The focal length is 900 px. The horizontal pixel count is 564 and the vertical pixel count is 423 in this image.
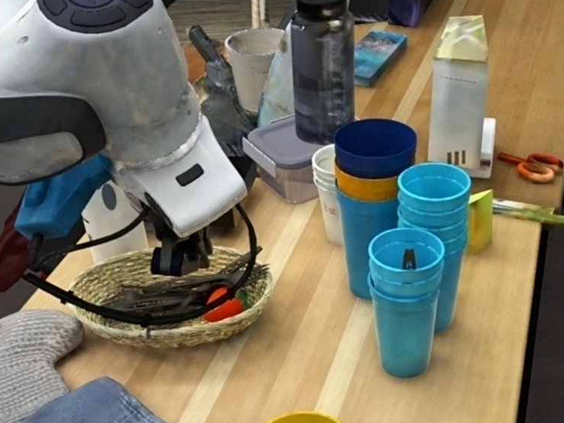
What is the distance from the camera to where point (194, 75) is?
6.619ft

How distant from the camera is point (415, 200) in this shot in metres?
0.91

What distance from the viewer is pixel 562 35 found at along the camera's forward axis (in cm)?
171.0

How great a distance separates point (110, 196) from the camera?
3.554 ft

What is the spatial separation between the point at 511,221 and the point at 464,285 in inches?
6.19

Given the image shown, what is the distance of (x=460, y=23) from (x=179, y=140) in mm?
689

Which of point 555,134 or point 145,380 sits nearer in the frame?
point 145,380

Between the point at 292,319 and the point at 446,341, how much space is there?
0.18m

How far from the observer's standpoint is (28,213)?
2.358ft

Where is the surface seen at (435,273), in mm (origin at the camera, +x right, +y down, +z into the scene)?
(151, 61, 881)

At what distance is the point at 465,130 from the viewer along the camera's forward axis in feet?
3.94

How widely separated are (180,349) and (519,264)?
0.43 metres

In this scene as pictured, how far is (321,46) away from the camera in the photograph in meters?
1.17

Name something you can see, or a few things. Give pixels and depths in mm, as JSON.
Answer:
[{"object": "orange cup", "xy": [355, 190], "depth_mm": 978}, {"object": "blue cup", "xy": [386, 254], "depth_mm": 932}, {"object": "navy cup", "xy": [397, 151], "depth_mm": 1028}, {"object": "orange scissors", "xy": [504, 157], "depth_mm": 1318}]

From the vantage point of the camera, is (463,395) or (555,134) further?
(555,134)

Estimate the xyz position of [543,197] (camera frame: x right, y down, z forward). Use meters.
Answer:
(0.366, -0.020, 1.236)

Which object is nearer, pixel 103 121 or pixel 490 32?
pixel 103 121

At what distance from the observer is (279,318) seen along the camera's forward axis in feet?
3.46
